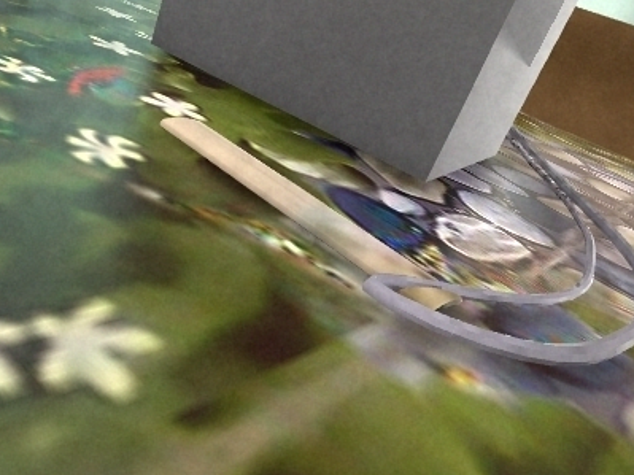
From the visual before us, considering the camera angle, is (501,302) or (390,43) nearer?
(501,302)

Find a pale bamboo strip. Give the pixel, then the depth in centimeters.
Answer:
(220, 150), 15.9 centimeters

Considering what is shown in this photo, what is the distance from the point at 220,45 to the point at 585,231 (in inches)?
6.52

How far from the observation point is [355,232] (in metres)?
0.141

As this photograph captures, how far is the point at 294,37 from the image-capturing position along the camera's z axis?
23.1 cm

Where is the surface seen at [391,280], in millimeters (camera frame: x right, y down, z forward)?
(15, 9, 123)

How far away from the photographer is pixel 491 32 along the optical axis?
20.0cm

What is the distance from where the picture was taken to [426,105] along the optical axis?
0.214 meters

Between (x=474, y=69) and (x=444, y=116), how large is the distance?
18mm

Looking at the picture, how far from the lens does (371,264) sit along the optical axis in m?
0.130

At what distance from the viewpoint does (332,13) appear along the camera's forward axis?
0.222 m

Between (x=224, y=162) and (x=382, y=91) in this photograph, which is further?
(x=382, y=91)

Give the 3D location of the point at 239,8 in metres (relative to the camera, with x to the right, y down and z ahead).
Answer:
(-0.032, -0.094, 0.239)

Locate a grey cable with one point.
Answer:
(444, 324)

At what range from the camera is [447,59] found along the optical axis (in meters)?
0.208

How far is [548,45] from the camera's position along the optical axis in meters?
0.304

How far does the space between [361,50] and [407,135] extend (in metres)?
0.036

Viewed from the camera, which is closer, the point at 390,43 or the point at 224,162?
the point at 224,162
